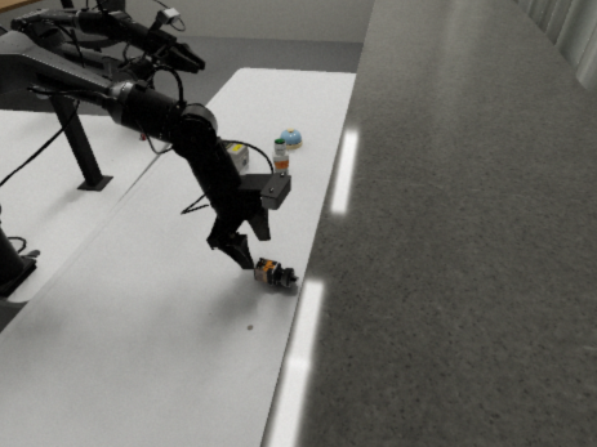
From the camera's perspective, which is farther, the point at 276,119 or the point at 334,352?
the point at 276,119

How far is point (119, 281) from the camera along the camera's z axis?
0.665 meters

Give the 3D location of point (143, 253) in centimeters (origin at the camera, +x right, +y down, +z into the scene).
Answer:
(-28.7, 5.5, 71.7)

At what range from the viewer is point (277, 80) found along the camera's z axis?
53.45 inches

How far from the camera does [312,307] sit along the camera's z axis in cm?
50.6

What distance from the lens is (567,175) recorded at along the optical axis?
28.37 inches

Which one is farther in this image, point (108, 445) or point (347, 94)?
point (347, 94)

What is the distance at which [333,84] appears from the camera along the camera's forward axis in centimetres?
132.4

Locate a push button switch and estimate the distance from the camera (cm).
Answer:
[281,153], 87.8 cm

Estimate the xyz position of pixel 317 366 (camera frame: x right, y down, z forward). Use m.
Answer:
(0.022, 0.163, 0.444)

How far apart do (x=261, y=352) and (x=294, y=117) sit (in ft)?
2.488

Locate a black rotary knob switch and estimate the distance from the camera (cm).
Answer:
[263,271], 63.8 cm

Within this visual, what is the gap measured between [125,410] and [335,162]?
538mm

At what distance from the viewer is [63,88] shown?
17.54 inches

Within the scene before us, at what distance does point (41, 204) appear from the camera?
0.850 m

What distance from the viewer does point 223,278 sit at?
66.8cm

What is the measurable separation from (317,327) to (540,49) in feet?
4.211

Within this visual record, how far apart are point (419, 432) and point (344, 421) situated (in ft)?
0.243
